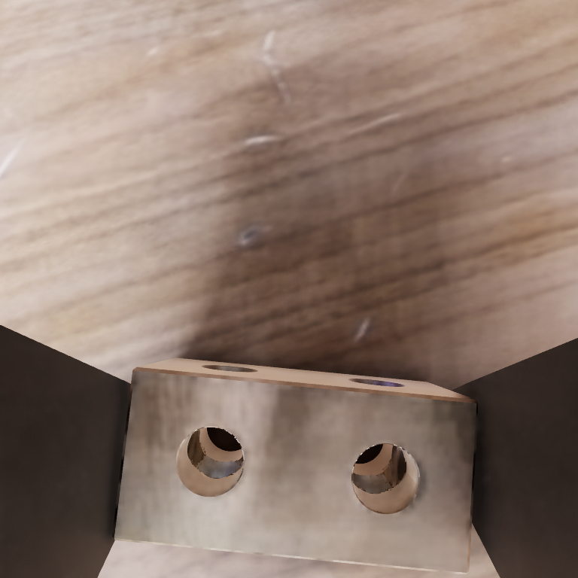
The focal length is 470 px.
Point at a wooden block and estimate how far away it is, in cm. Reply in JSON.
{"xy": [423, 460], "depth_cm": 8.1}
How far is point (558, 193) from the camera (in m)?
0.116
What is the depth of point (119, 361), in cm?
11.2
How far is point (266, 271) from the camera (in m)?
0.114
